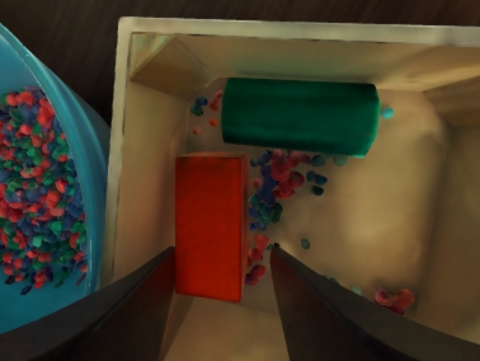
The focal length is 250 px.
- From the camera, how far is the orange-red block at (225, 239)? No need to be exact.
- approx. 10cm
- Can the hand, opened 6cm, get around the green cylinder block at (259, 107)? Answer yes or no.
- yes
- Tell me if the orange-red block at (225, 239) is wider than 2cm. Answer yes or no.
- yes
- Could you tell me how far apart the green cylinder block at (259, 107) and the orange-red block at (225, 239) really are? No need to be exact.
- approx. 6cm
